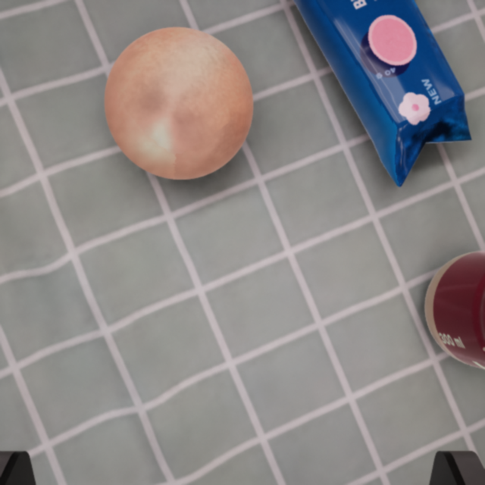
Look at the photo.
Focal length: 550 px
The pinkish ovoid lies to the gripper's left.
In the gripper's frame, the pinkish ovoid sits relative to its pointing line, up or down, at 5.3 centimetres up.
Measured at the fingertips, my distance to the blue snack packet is 18.8 centimetres.
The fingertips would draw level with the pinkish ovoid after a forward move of 11.9 centimetres.
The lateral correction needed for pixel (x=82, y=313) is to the left.
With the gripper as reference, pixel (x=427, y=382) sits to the right.
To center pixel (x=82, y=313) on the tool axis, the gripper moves 7.0 centimetres left and 4.0 centimetres down.
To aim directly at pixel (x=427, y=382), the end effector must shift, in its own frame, down.
